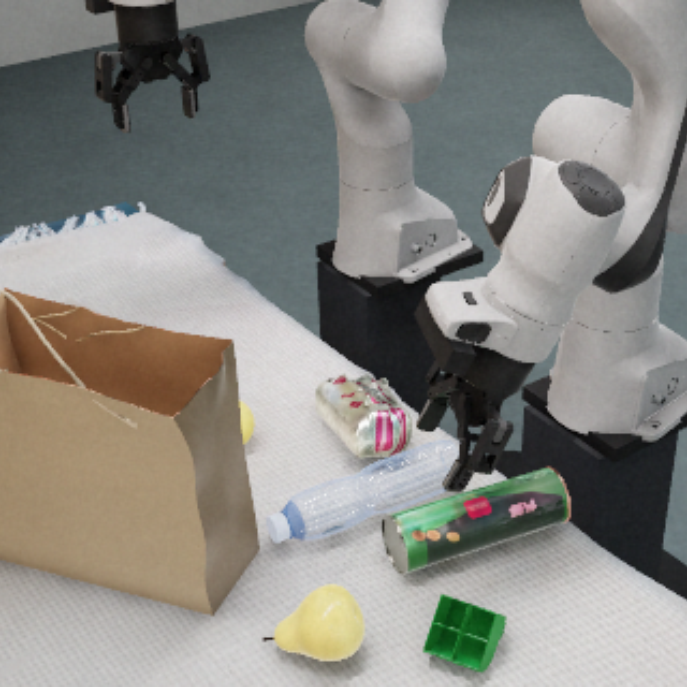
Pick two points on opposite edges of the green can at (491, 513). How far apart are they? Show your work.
Real span ~ 20.9 cm
Edges: (384, 548), (566, 489)
Span in pixels = sqrt((566 - 384)**2 + (548 - 489)**2) = 191 px
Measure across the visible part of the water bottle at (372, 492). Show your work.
Real span ~ 5.4 cm
Edges: (364, 468), (380, 512)
Span in pixels = sqrt((380 - 364)**2 + (512 - 468)**2) = 47 px
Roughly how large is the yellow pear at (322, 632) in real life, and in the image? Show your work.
Real span ~ 7.3 cm
Edges: (300, 653), (356, 600)
Span in pixels = sqrt((356 - 300)**2 + (653 - 600)**2) = 77 px
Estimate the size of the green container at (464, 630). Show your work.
Real span ~ 6.9 cm
Edges: (431, 622), (498, 646)
Span in pixels = sqrt((498 - 431)**2 + (646 - 622)**2) = 71 px
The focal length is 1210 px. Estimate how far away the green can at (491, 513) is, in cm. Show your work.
Distance from the camera = focal length * real span / span in pixels = 1210 * 20.9 / 191 = 132.4 cm
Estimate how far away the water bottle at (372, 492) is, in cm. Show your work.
Distance from the camera = focal length * real span / span in pixels = 1210 * 5.4 / 47 = 139.0 cm
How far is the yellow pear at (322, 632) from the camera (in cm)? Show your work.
Distance from the camera = focal length * real span / span in pixels = 1210 * 7.3 / 77 = 114.7 cm
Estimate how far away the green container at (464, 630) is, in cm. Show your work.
Distance from the camera = focal length * real span / span in pixels = 1210 * 6.9 / 71 = 117.6 cm
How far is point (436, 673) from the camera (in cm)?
117.5
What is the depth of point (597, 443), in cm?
147.7
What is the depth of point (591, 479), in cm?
149.5
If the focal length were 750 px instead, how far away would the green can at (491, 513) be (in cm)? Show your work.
Distance from the camera = focal length * real span / span in pixels = 750 * 20.9 / 191 = 82.1 cm
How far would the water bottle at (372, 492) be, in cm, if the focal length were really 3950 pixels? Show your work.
Distance from the camera = focal length * real span / span in pixels = 3950 * 5.4 / 47 = 453.8 cm
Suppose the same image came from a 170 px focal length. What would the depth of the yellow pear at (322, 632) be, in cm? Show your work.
Distance from the camera = focal length * real span / span in pixels = 170 * 7.3 / 77 = 16.1 cm
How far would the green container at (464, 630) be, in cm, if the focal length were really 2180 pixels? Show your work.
Distance from the camera = focal length * real span / span in pixels = 2180 * 6.9 / 71 = 211.9 cm
